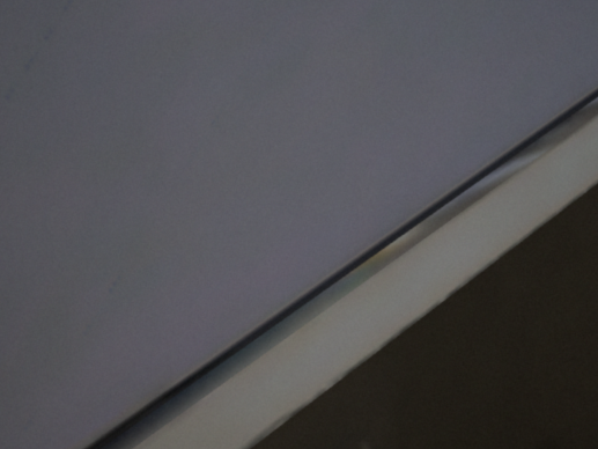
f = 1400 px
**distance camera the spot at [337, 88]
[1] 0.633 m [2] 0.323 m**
[2]

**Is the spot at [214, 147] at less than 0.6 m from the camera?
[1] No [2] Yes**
[2]

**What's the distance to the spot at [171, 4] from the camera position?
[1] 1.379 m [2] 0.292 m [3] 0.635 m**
[2]

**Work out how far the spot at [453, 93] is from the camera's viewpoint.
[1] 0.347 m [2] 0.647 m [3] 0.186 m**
[1]

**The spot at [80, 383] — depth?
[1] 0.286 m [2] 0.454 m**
[1]

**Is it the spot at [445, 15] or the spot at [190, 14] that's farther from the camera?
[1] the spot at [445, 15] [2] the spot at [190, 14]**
[1]

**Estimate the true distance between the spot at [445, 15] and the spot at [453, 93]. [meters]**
0.019 m

